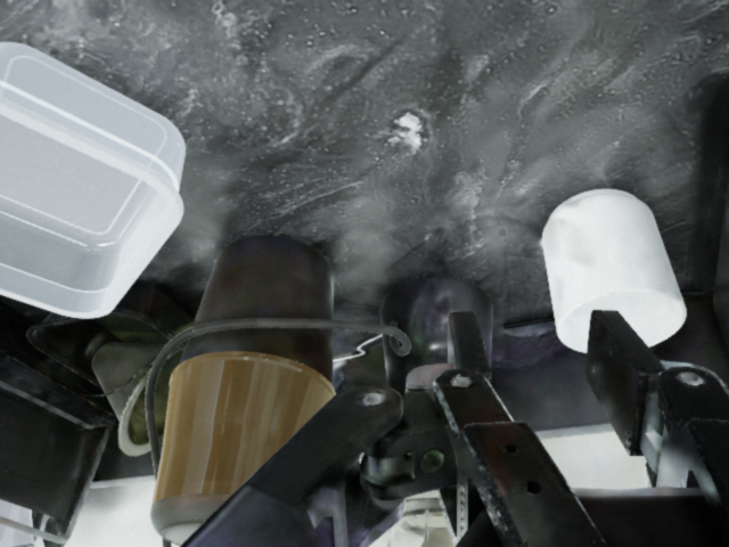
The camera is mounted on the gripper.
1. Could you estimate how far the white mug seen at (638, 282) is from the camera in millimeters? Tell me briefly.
Depth: 350 millimetres.
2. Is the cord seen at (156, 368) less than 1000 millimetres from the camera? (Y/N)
Y
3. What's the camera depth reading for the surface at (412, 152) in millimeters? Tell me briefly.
Estimated at 387 millimetres.
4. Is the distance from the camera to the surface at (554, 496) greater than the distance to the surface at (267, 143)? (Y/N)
N
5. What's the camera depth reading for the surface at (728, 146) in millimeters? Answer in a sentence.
It's roughly 372 millimetres from the lens.
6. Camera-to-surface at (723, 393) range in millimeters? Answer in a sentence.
The surface at (723, 393) sits about 114 millimetres away.
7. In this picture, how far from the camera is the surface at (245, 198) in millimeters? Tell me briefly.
Roughly 429 millimetres.
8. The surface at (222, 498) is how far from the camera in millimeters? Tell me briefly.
Roughly 336 millimetres from the viewpoint.
